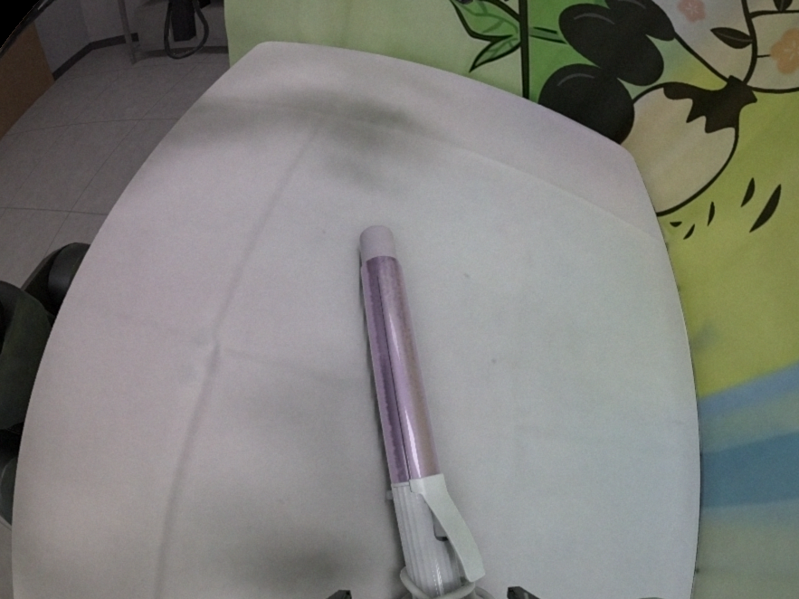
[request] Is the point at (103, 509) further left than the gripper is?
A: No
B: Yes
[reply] B: Yes
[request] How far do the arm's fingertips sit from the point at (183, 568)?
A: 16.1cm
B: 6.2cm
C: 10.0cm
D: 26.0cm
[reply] A: 16.1cm
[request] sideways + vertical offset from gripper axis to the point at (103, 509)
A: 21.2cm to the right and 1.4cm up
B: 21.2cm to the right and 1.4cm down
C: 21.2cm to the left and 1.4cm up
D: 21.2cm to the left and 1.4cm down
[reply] D: 21.2cm to the left and 1.4cm down
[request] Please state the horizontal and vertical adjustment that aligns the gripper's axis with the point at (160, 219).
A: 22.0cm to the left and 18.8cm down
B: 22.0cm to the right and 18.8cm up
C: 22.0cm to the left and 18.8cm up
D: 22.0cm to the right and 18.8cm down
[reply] C: 22.0cm to the left and 18.8cm up
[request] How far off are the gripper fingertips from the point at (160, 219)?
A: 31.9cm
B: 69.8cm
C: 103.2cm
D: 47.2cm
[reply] A: 31.9cm
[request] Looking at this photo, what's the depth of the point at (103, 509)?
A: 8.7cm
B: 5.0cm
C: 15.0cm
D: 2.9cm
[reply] C: 15.0cm
